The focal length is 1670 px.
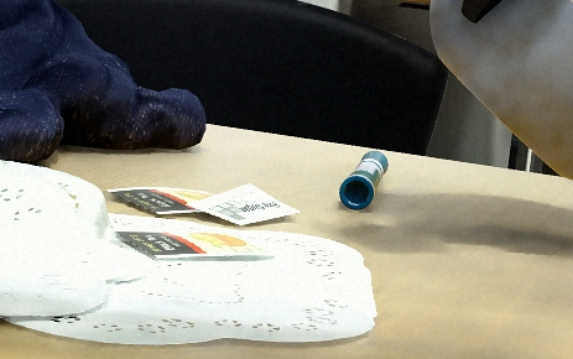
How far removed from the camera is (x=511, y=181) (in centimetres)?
113.9

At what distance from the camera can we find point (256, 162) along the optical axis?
1096mm

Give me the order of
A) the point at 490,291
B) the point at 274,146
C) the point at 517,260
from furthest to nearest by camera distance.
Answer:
1. the point at 274,146
2. the point at 517,260
3. the point at 490,291

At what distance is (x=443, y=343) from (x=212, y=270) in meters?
0.127

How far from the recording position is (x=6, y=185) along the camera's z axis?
0.803 m

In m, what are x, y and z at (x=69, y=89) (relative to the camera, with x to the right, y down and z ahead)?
(-0.134, -0.056, 1.035)

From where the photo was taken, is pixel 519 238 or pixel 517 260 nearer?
pixel 517 260

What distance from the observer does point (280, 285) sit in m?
0.737

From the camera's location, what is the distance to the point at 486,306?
74.9cm

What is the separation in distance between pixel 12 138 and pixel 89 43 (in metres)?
0.296

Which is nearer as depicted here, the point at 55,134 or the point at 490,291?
the point at 490,291

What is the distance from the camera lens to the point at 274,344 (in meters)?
0.642

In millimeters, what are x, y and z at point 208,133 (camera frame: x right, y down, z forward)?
(-57, -34, 1212)

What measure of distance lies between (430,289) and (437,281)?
0.062 feet

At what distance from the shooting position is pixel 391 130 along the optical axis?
62.83 inches

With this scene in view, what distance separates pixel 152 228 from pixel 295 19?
0.813 m

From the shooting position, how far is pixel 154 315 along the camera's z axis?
25.92 inches
